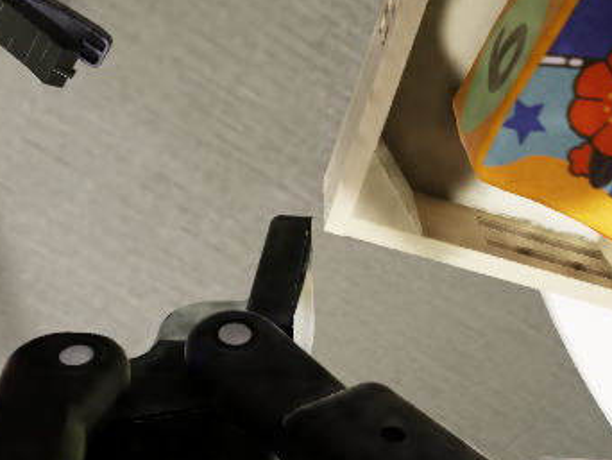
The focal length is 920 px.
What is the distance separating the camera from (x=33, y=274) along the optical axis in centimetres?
124.7

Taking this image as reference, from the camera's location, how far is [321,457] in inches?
3.54

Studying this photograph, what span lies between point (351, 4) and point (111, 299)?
0.509 meters

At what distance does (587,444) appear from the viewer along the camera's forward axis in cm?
133.4

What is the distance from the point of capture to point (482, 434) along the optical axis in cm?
133.2

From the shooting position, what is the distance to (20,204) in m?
1.206

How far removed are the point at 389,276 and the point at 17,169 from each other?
1.657ft

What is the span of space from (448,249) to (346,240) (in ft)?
2.803

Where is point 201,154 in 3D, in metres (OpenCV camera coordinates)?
(-0.133, -0.095, 1.171)

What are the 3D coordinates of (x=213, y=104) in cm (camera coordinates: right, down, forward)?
(-11.4, -15.4, 114.4)

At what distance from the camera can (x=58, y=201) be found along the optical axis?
1.202 metres

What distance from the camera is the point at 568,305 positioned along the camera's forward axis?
0.429 meters

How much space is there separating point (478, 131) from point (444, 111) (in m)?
0.066

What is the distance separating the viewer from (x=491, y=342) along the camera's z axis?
1.270 metres

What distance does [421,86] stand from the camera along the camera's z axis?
15.10 inches

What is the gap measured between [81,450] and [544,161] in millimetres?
244

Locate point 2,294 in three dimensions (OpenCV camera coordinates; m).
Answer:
(-0.417, 0.089, 1.261)
